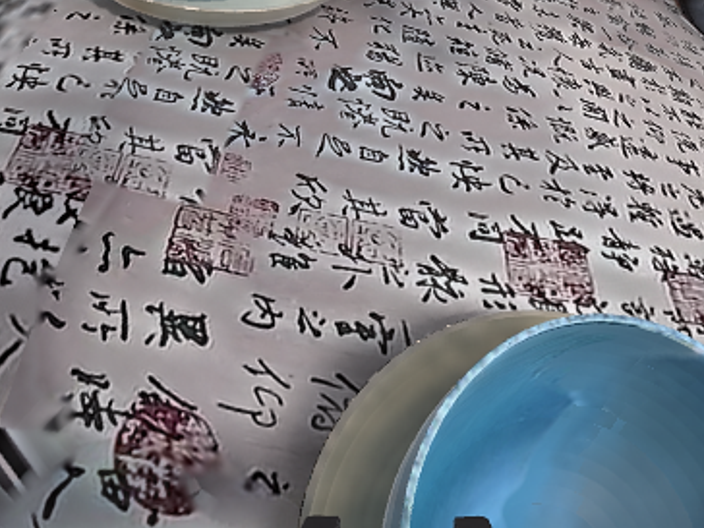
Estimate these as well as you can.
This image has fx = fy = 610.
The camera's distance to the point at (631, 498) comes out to 20.7 centimetres.
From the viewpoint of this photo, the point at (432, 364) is 22.4 centimetres away.
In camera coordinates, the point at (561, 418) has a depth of 21.0 centimetres.
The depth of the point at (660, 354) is 19.2 centimetres.
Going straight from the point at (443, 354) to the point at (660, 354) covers 7.9 centimetres.
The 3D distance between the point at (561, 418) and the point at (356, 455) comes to 7.6 centimetres.
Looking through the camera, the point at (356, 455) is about 20.3 centimetres away.
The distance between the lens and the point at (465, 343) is 22.9 centimetres.
